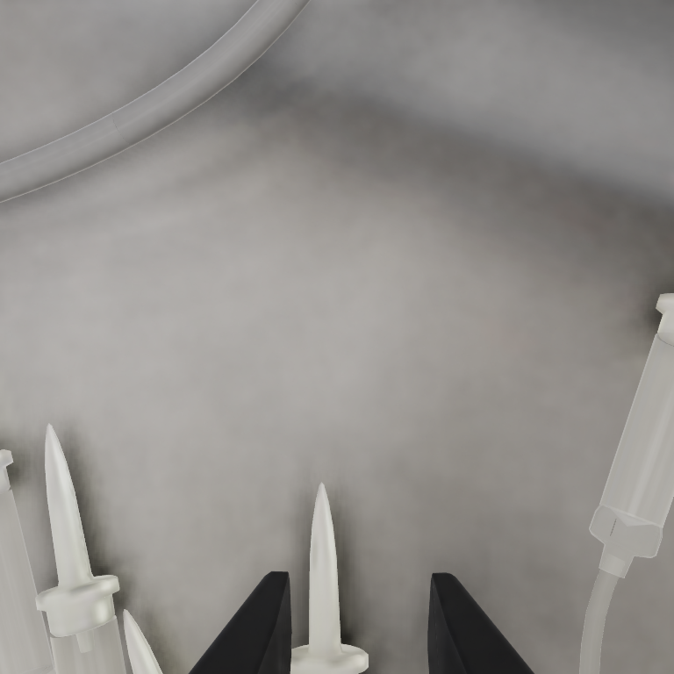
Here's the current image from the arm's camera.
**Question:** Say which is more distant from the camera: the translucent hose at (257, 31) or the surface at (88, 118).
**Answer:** The surface at (88, 118).

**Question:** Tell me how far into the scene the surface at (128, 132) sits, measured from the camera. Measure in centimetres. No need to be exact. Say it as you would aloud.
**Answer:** Twelve centimetres.

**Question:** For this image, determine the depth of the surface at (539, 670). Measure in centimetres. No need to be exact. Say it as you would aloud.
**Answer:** Fourteen centimetres.

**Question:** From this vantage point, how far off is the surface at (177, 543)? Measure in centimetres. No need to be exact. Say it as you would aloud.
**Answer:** Fourteen centimetres.

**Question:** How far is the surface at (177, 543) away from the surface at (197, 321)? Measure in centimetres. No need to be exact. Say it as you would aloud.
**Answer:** Four centimetres.

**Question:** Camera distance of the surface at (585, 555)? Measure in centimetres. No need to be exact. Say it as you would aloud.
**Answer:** Fourteen centimetres.

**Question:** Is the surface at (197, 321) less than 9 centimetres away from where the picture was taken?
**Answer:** No.

